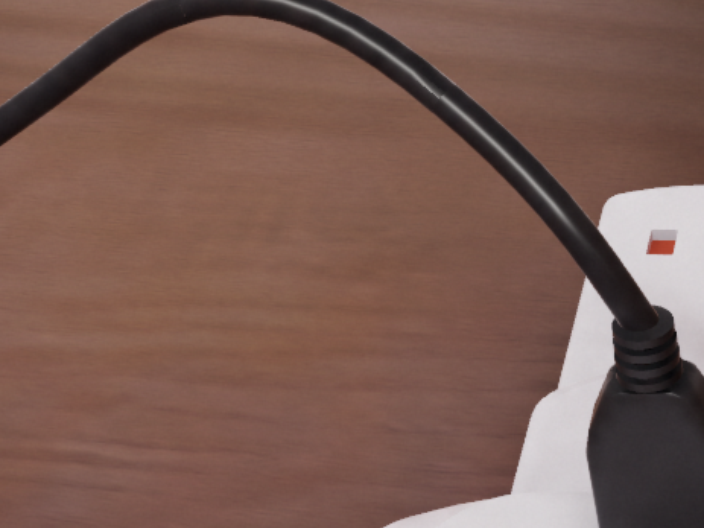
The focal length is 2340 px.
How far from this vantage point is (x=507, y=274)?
439mm

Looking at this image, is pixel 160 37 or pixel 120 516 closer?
pixel 120 516

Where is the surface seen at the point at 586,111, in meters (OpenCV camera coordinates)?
(0.048, -0.031, 0.480)

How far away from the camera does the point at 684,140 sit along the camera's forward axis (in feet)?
1.54

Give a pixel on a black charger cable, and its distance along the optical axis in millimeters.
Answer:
(110,46), 287 millimeters

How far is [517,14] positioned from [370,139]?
0.182 ft

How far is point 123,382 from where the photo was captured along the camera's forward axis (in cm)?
42.3

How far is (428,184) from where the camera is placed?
46.4 centimetres

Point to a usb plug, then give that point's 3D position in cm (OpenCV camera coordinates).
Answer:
(666, 484), at (3.7, 2.6, 27.6)

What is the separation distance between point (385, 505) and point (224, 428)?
36 millimetres

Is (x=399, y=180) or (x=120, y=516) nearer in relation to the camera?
(x=120, y=516)

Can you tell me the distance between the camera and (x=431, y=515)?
0.31 m

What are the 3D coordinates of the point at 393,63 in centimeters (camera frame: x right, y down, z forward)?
(0.5, -2.3, 27.0)

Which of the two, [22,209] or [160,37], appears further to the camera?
[160,37]

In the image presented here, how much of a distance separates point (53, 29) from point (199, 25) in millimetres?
33

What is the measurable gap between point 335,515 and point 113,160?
0.12m

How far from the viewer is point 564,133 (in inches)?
18.68

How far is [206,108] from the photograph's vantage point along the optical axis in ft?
1.62

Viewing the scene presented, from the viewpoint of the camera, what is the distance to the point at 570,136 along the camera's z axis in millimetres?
473
